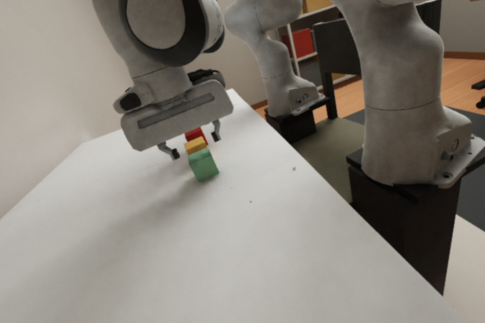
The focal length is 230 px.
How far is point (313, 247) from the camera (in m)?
0.279
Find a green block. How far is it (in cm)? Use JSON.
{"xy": [200, 163], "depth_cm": 46.3}
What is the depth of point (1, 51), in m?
0.833
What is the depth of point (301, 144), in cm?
84.4
